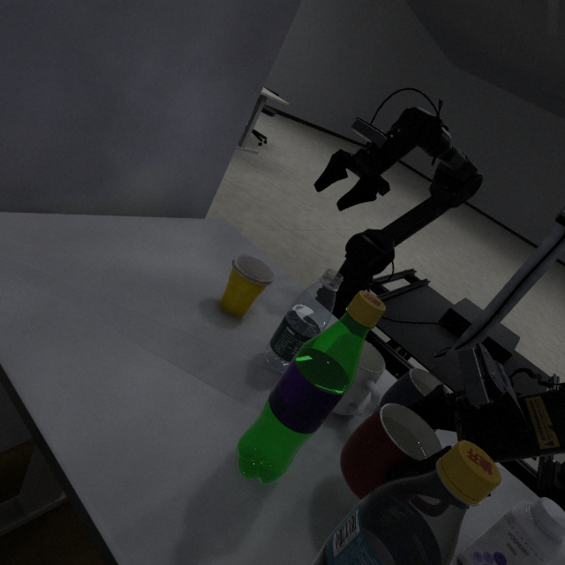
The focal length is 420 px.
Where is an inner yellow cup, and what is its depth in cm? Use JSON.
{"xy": [259, 274], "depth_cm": 72.2}
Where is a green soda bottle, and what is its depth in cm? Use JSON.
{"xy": [267, 455], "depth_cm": 42.9}
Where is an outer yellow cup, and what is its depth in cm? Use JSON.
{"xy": [239, 286], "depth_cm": 66.9}
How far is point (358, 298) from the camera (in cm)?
36.8
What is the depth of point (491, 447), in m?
0.404
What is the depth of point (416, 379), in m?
0.687
